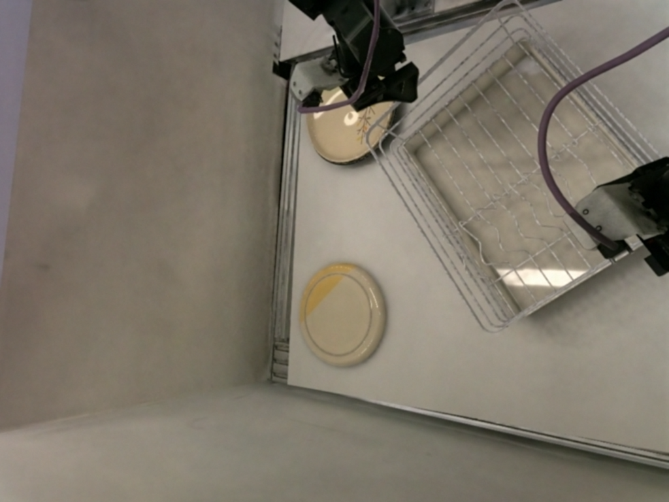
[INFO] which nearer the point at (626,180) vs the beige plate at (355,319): point at (626,180)
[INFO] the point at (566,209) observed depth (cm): 42.6
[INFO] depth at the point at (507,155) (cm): 85.9
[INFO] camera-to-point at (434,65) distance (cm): 80.4
